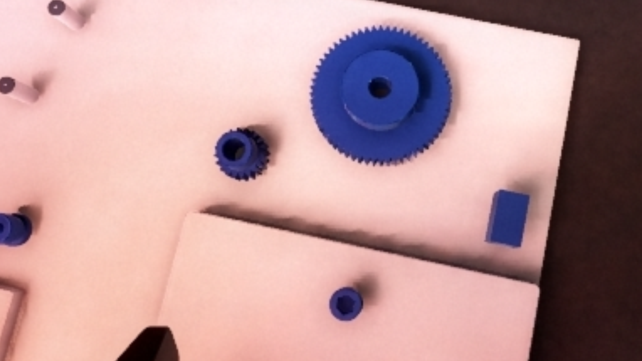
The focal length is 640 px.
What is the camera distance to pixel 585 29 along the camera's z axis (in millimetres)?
284

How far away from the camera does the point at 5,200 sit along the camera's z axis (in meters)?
0.299

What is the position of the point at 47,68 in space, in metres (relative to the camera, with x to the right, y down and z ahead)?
(-0.125, -0.052, 0.305)

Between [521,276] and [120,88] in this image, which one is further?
[120,88]

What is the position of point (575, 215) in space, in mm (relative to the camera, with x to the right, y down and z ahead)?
(113, 16, 274)

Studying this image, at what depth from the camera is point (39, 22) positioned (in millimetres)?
308

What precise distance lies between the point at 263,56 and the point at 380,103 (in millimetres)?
65

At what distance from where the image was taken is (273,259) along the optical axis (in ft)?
0.880

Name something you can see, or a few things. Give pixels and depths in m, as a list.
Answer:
- small blue stepped cylinder [14,225]: 0.283 m

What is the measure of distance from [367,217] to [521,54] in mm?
102

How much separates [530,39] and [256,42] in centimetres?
12.6

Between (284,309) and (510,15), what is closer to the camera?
(284,309)

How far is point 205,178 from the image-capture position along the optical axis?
0.290m

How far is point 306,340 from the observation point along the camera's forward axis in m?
0.263

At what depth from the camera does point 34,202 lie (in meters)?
0.298

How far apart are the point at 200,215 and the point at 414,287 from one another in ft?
0.308

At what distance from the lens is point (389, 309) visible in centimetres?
26.0
